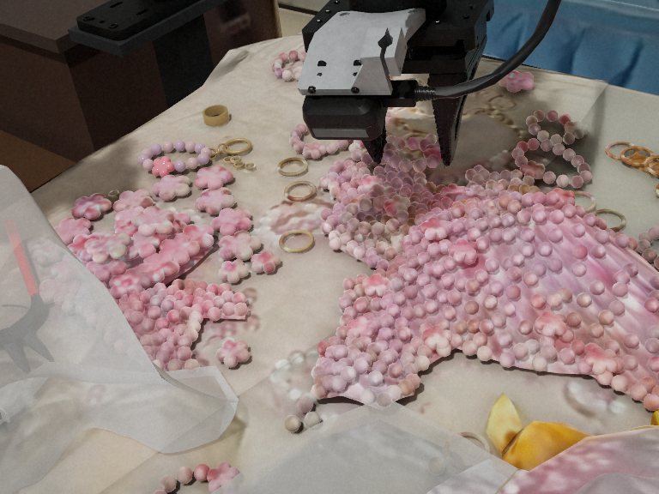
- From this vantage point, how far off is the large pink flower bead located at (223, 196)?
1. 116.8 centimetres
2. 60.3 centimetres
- 2
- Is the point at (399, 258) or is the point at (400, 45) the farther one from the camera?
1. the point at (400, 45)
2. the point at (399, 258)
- 2
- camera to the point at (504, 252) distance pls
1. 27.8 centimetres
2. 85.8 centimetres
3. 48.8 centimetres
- 3
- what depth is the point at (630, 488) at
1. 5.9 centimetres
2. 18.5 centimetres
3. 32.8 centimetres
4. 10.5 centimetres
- 3
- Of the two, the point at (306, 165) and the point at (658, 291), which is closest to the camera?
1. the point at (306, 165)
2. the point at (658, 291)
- 2
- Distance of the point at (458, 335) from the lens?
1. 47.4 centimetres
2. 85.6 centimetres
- 1
